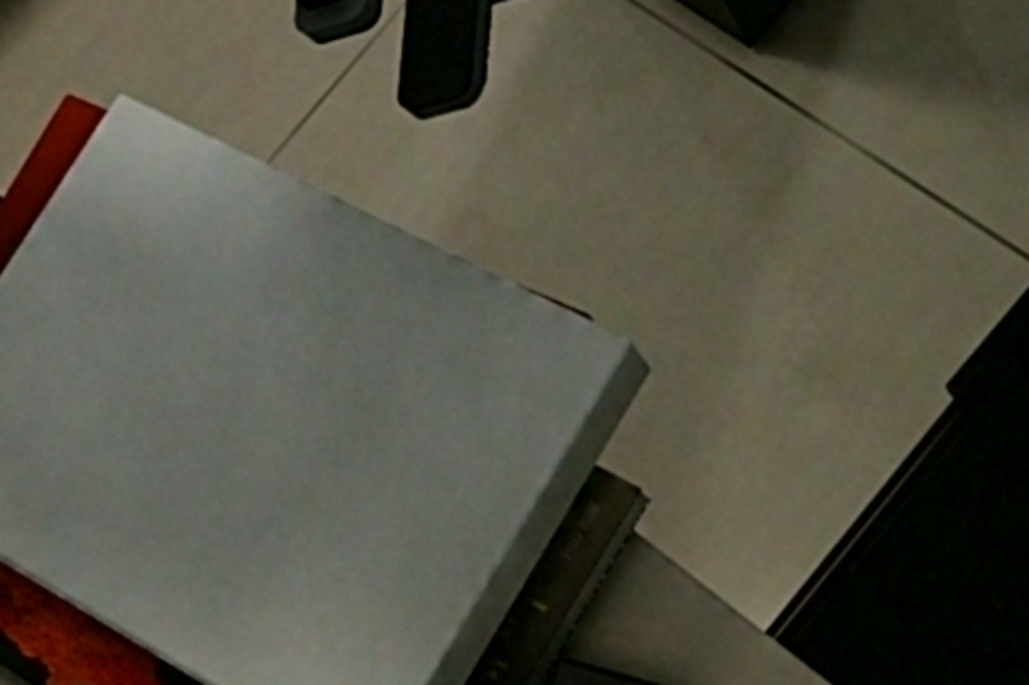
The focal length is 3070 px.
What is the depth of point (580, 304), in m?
1.768
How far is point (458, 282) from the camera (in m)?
0.906
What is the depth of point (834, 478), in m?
1.664
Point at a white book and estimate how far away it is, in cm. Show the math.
Location: (200, 400)
Endpoints: (132, 639), (387, 221)
Size in the image = √((387 − 132)² + (639 − 221)²) = 490 px
Real size ≈ 14.5 cm
Distance from the camera = focal length × real size ÷ size in the image = 3070 × 14.5 ÷ 490 = 90.8 cm
